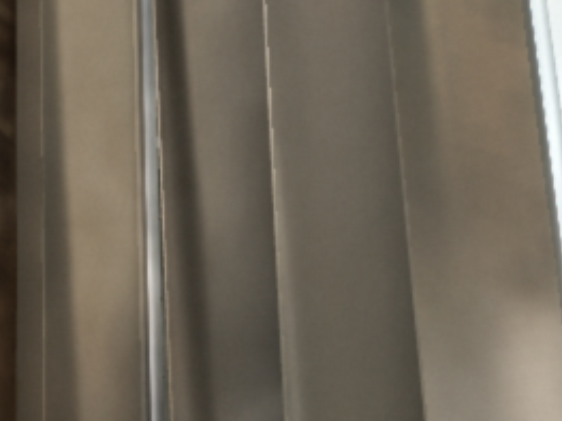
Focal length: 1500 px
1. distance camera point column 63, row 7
Roughly 33.0 centimeters from the viewpoint.
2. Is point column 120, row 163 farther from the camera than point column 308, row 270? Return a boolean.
True
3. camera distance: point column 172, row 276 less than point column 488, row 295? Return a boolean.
False
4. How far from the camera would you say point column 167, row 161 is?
I'd estimate 28.8 centimeters.
